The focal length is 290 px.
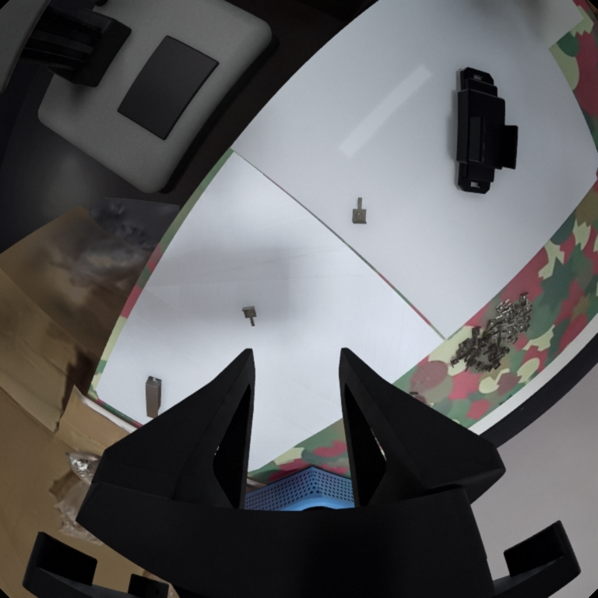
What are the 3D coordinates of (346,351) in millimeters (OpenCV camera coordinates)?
(18, 20, 107)

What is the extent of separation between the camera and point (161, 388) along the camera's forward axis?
23.0cm

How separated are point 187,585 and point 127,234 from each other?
0.863 meters

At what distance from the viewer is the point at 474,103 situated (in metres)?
0.110

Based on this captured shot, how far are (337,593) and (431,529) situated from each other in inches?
0.69

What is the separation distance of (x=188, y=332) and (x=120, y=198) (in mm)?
723

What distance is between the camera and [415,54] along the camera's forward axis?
0.362 feet

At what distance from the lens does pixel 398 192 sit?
15.3 centimetres

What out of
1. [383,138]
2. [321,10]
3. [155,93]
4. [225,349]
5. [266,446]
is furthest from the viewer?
[321,10]

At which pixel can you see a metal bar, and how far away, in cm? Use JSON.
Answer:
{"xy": [153, 381], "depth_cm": 21.8}

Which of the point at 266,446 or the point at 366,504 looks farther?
the point at 266,446

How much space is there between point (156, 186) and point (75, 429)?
0.514 meters

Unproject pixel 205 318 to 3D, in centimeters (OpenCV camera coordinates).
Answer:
(-6.6, 1.4, 19.3)

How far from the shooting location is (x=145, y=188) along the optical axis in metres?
0.545

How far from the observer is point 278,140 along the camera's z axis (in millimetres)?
138

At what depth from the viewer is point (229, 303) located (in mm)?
187

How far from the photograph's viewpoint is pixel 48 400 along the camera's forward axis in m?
0.323

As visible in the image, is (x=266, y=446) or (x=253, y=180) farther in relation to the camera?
(x=266, y=446)
